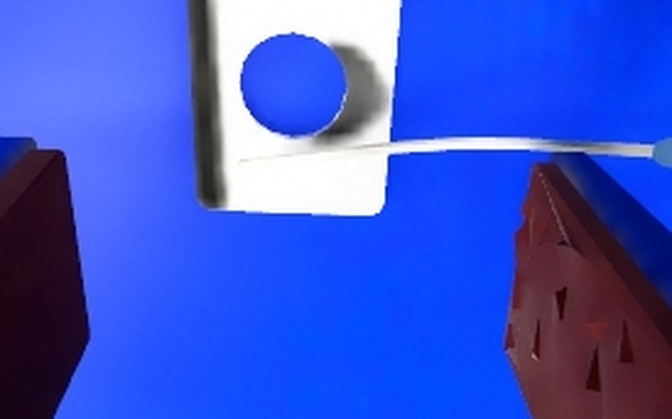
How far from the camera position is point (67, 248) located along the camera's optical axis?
7.4cm

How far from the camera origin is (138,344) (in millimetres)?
133

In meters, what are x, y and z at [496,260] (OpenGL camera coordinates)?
(0.027, -0.009, -0.127)

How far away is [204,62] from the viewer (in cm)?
11.1

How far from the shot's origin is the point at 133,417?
140 millimetres

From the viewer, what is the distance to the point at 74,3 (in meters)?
0.110

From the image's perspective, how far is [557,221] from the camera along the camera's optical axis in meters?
0.066

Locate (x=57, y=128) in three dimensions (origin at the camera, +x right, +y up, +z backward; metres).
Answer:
(-0.041, 0.012, -0.117)

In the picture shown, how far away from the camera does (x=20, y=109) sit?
0.116 m

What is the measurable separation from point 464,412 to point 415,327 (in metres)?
0.022

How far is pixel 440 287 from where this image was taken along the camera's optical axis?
129 mm

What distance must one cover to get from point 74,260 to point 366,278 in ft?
0.200

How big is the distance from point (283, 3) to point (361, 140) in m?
0.022

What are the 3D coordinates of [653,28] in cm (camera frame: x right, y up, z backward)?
(4.5, 2.6, -11.2)

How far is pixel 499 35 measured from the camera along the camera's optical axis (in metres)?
0.112
